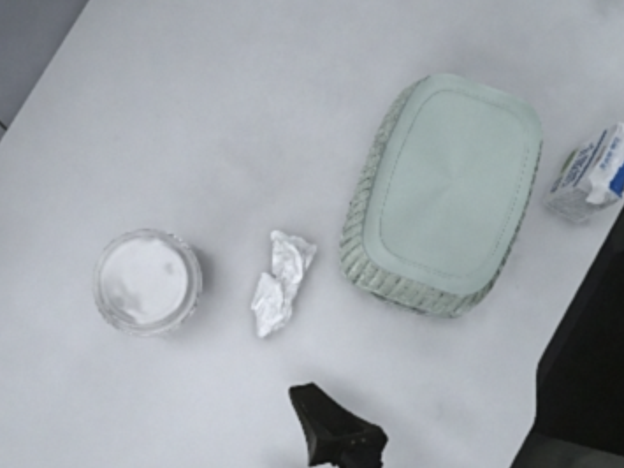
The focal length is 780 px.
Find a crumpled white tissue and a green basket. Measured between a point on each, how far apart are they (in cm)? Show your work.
Crumpled white tissue: at (290, 259), depth ≈ 74.7 cm
Green basket: at (471, 139), depth ≈ 67.8 cm
Gap in the image plane ≈ 18.8 cm
Depth gap = 74.7 − 67.8 = 6.9 cm
Distance = √(gap in the image plane² + depth gap²) = √(18.8² + 6.9²) = 20.0 cm
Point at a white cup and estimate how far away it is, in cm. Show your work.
Pixel: (136, 287)
Opposite edges: (91, 283), (202, 283)
Span in the image = 202 − 91 = 111 px
Actual span ≈ 9.2 cm
Distance = focal length × actual span / span in the image = 780 × 9.2 / 111 = 64.6 cm
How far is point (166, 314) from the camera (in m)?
0.64
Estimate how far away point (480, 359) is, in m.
0.77
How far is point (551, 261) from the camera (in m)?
0.78
